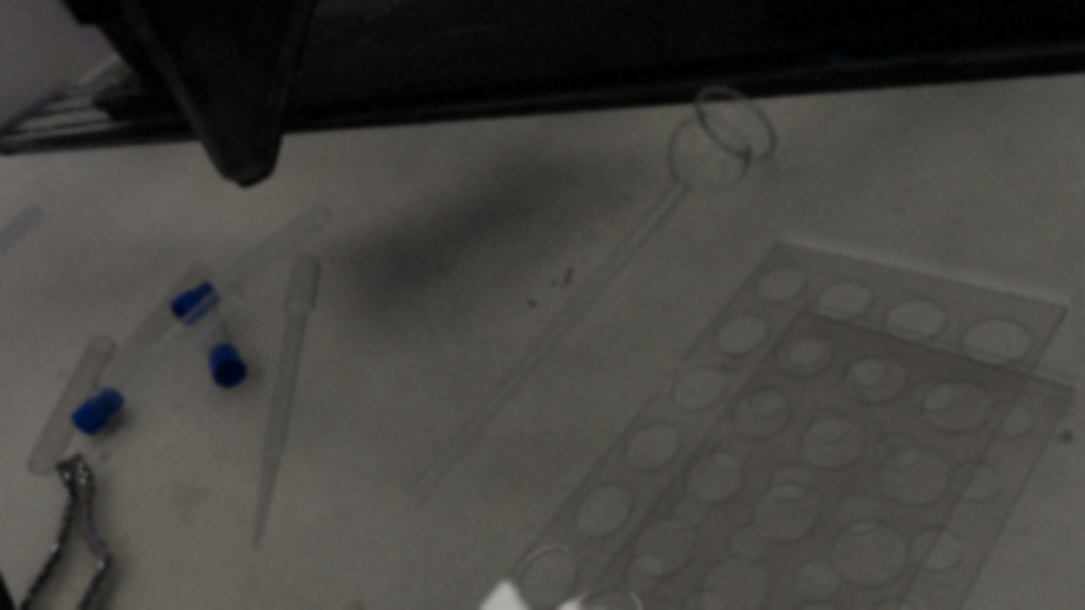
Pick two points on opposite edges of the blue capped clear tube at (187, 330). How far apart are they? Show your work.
Real span ≈ 7.8 cm
Edges: (95, 414), (239, 285)
Span in pixels = √((239 − 95)² + (414 − 285)²) = 193 px
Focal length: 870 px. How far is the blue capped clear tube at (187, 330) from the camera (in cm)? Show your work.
Depth = focal length × real span ÷ span in pixels = 870 × 7.8 ÷ 193 = 35.2 cm
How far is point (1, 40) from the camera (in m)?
0.877
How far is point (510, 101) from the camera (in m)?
0.482
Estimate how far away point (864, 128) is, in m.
0.315
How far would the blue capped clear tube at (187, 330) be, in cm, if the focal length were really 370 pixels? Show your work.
Depth = focal length × real span ÷ span in pixels = 370 × 7.8 ÷ 193 = 15.0 cm
